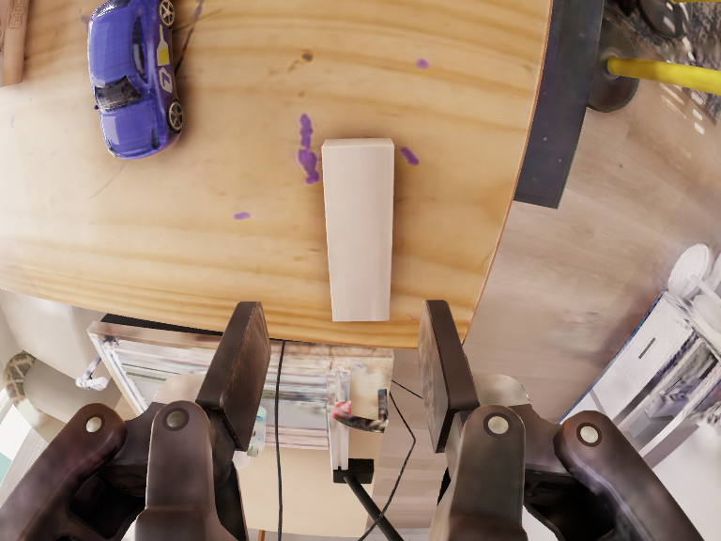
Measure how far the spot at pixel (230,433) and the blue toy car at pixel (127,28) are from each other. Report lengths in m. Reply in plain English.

About 0.129 m, straight-line.

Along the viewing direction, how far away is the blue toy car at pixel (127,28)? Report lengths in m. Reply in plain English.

It's roughly 0.077 m from the lens.

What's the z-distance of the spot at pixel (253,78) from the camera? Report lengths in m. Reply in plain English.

Looks like 0.110 m.

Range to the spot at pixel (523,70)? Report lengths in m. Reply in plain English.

Approximately 0.106 m.

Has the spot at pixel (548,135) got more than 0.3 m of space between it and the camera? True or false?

True.

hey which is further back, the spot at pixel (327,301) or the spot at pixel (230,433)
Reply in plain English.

The farther one is the spot at pixel (327,301).

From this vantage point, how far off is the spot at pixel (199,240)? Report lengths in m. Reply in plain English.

About 0.145 m.

